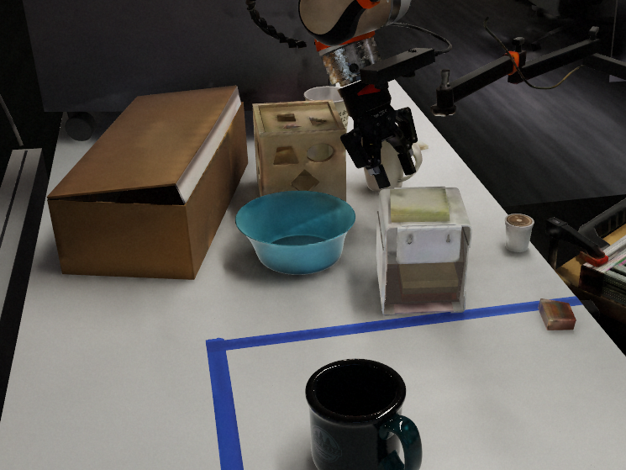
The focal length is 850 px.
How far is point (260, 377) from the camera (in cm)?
104.4
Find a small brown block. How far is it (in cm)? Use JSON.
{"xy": [566, 321], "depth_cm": 113.8}
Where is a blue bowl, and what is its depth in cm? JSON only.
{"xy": [295, 246], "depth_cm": 120.0}
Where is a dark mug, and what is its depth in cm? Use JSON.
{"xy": [359, 445], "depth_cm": 85.8}
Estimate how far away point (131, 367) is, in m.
1.058
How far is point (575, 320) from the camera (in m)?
1.138
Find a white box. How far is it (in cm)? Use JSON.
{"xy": [425, 250], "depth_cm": 111.4}
